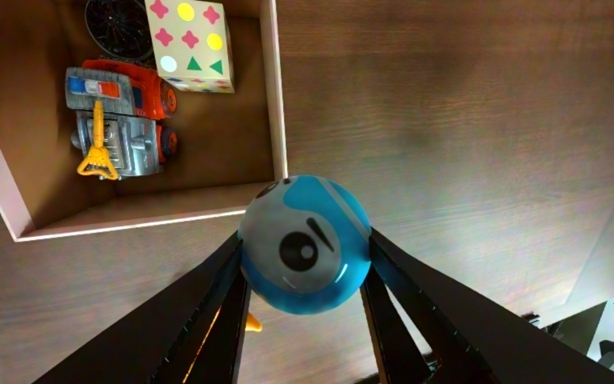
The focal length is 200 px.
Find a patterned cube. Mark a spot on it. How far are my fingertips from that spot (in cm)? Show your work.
Where the fingertips would meet: at (304, 231), depth ≈ 10.1 cm
Patterned cube: at (190, 64), depth ≈ 16.7 cm
Ahead = object depth - fingertip depth = 16.7 - 10.1 = 6.6 cm
Right of the fingertips ≈ -9.5 cm
Down from the fingertips ≈ -12.5 cm
Straight-line distance = √(ahead² + right² + down²) = √(6.6² + (-9.5)² + (-12.5)²) = 17.0 cm
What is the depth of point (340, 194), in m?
0.077
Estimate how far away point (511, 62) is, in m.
0.312
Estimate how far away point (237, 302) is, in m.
0.079
